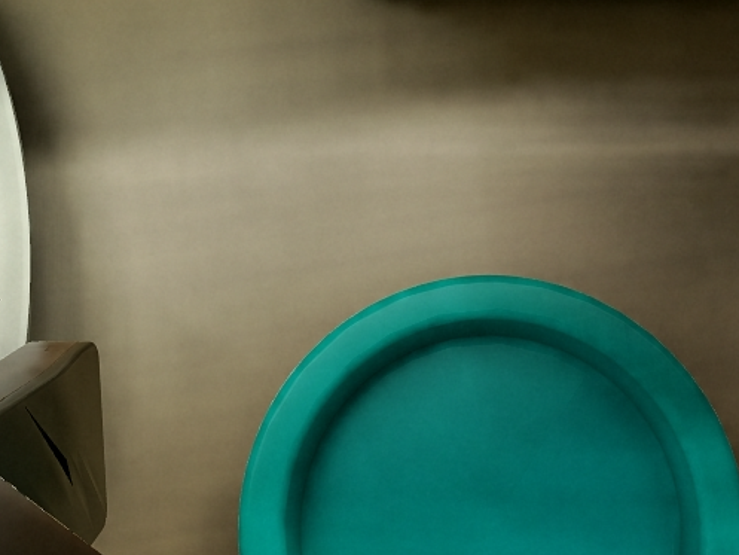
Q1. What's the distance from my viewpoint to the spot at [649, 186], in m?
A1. Depth: 0.169 meters.

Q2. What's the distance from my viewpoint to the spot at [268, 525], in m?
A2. Depth: 0.107 meters.

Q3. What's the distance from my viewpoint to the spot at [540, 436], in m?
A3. Depth: 0.113 meters.

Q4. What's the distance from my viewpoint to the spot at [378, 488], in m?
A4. Depth: 0.112 meters.

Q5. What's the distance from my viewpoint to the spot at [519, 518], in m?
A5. Depth: 0.111 meters.

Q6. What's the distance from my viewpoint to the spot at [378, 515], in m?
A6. Depth: 0.112 meters.

